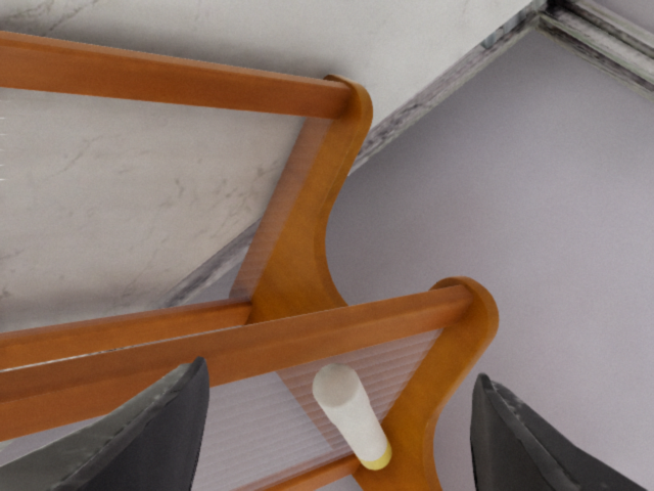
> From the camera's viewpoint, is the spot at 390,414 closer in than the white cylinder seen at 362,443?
No
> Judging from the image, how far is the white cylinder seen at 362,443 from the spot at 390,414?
5.5 centimeters
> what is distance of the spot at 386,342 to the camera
31.3 centimeters
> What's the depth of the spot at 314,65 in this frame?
40.0 centimeters
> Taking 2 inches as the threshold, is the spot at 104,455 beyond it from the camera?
Yes
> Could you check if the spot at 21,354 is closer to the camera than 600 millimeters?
Yes
